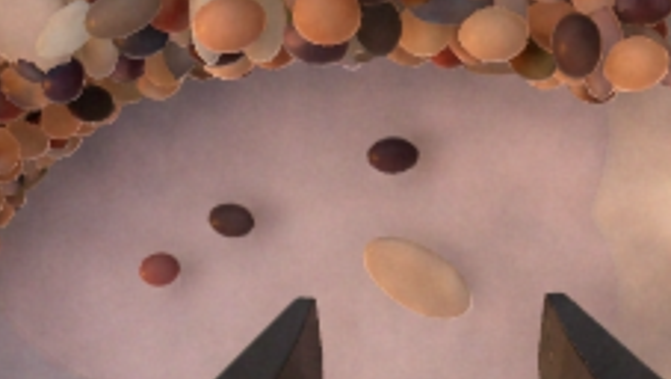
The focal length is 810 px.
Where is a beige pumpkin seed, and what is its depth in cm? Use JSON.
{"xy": [403, 265], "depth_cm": 12.1}
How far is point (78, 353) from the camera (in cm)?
13.2
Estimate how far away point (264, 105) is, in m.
0.111
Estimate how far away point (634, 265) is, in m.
0.125
